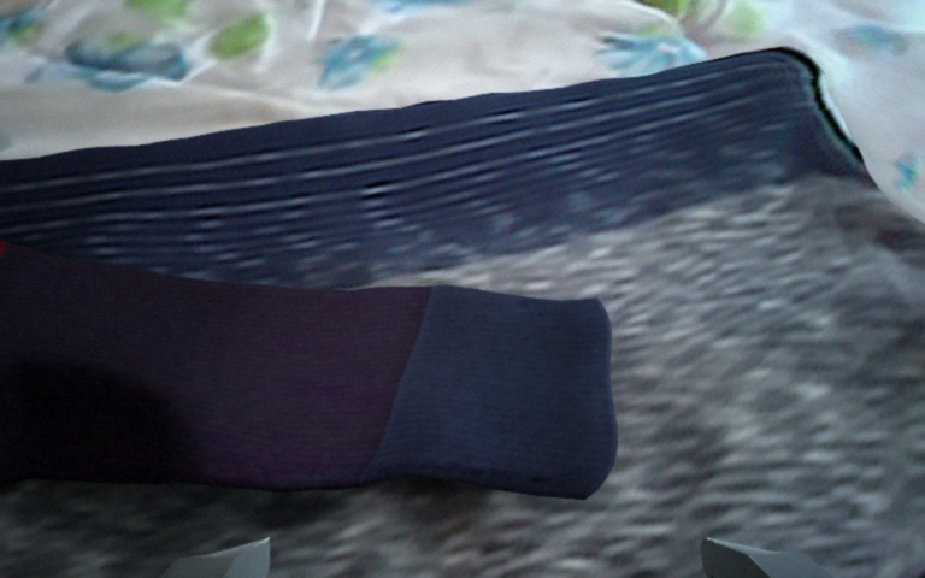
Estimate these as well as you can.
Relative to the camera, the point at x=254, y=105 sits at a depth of 0.537 meters.
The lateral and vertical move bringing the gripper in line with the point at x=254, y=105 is 0.123 meters to the left and 0.167 meters up.
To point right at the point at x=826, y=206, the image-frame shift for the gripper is up.
